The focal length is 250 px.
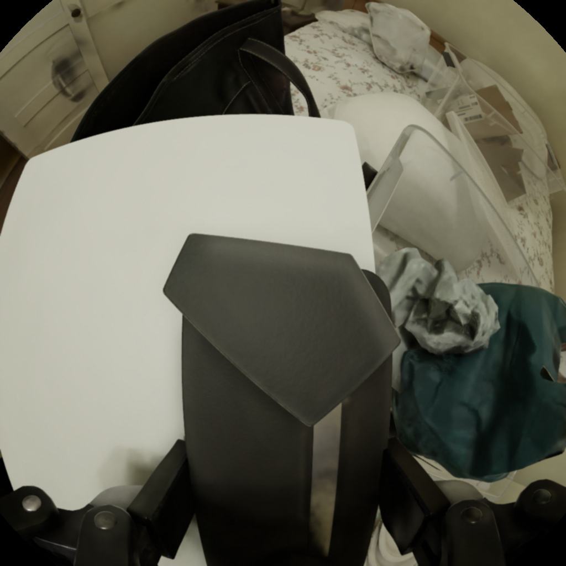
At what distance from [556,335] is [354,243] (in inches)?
15.46

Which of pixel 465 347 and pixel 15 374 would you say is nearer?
pixel 15 374

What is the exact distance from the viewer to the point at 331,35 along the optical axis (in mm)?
606

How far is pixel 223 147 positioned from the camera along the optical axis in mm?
93

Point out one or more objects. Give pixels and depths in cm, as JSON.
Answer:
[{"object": "white bag", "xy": [401, 29], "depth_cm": 43.9}]

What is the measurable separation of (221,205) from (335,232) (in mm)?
43

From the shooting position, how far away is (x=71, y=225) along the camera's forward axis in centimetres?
8.2

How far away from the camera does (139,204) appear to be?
0.281 feet

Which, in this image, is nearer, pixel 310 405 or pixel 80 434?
pixel 310 405

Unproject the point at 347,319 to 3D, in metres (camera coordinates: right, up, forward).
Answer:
(0.010, -0.005, 0.037)

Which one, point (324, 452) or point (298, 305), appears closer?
point (298, 305)

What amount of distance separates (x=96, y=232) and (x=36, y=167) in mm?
87

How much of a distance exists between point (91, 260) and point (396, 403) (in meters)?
0.405

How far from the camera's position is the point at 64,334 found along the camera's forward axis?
0.073 meters

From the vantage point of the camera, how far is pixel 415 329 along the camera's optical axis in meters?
0.293

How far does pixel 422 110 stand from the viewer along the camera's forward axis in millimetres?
409

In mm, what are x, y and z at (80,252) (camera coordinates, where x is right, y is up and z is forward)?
(-84, 13, 80)

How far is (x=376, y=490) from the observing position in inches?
2.28
